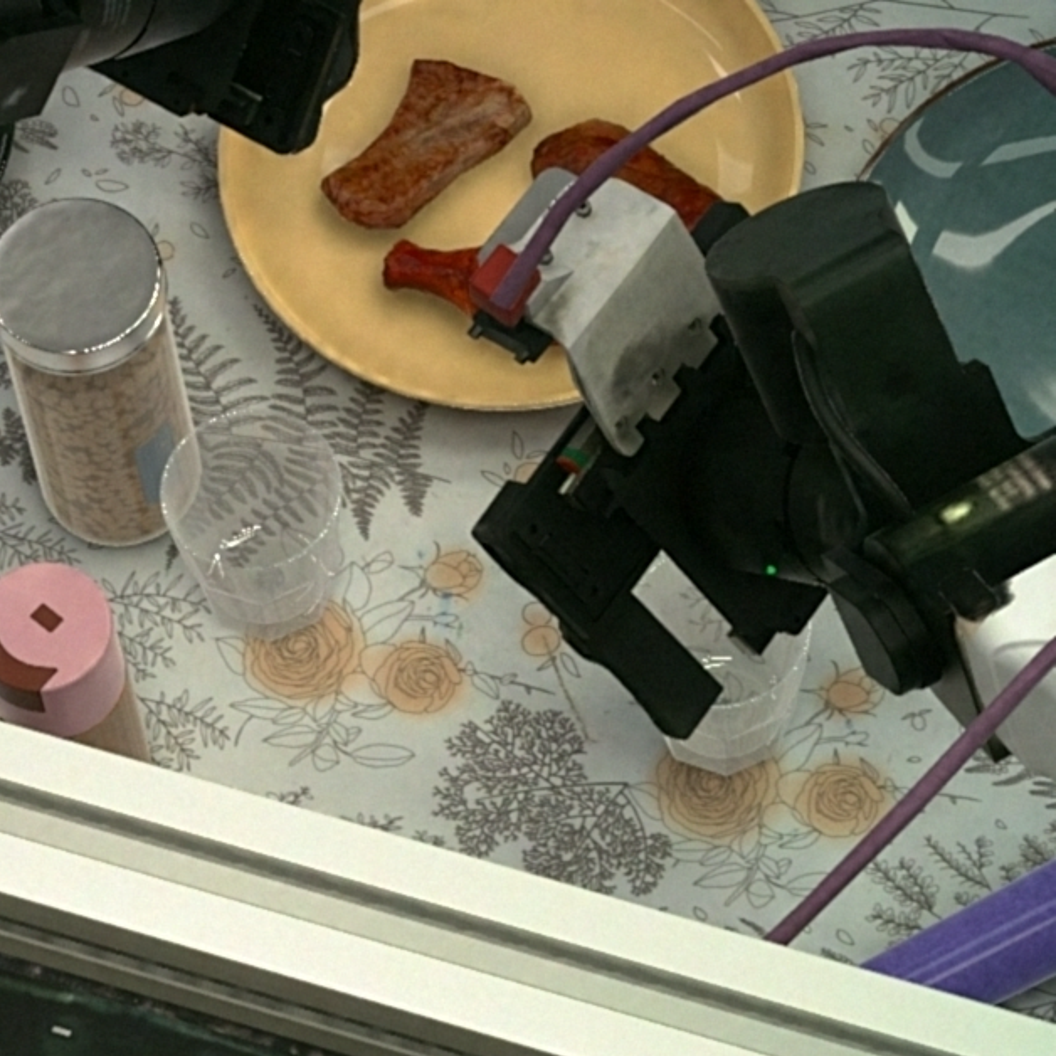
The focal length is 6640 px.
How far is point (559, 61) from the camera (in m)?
2.309
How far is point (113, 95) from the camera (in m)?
2.329
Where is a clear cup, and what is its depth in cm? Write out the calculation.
Position in the image: (271, 478)
Endpoints: (182, 558), (342, 483)
Size in the image = sqrt((342 - 182)^2 + (558 - 483)^2) = 177 px
True size ≈ 5.8 cm
Distance from the camera = focal length * true size / size in the image = 6640 * 5.8 / 177 = 217.6 cm
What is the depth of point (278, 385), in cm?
227.5
